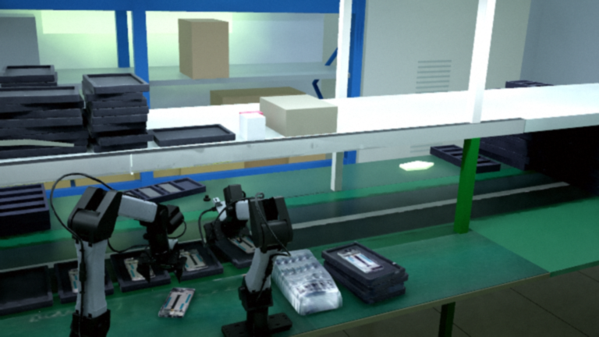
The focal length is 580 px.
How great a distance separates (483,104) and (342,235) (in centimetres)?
92.7

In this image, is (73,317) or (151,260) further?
(151,260)

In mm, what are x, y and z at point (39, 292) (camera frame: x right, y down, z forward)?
(-817, 391, 1812)

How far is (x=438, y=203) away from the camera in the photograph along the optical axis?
2721mm

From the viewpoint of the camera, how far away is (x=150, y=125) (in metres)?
2.072

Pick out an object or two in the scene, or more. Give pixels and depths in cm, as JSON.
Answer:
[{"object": "black tray", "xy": [21, 298], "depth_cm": 177.8}, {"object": "translucent plastic package", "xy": [322, 288], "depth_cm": 178.9}]

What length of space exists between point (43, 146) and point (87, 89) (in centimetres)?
21.5

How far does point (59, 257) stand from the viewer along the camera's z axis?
6.821 feet

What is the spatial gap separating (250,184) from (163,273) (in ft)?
3.298

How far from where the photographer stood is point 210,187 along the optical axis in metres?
2.838

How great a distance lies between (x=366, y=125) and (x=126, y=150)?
2.909ft

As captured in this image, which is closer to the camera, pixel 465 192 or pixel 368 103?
pixel 465 192

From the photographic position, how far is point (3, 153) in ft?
5.317

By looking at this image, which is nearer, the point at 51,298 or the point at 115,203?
the point at 115,203

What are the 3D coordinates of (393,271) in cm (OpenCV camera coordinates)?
(30.3, 33.1, 186.1)

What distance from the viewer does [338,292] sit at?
1.793 metres

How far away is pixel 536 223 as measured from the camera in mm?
2522

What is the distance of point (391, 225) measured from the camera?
2.449 metres
